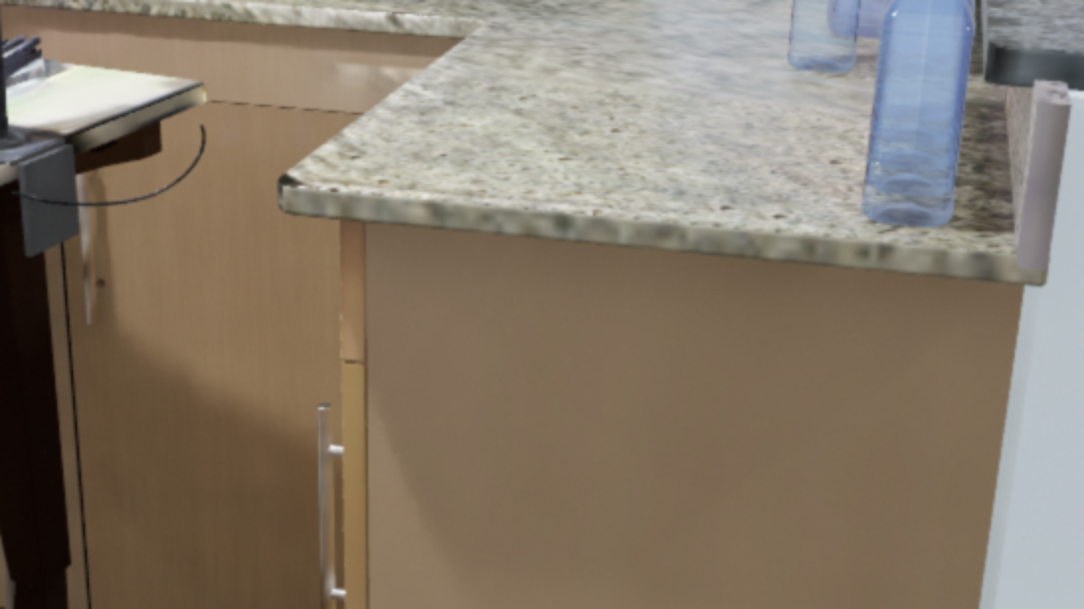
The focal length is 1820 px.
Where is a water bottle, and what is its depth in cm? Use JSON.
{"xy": [833, 36], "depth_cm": 158.0}
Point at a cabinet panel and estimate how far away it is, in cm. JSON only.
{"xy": [349, 277], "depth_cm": 131.7}
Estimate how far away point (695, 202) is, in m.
1.231
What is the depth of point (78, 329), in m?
2.013
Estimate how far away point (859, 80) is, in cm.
157.8
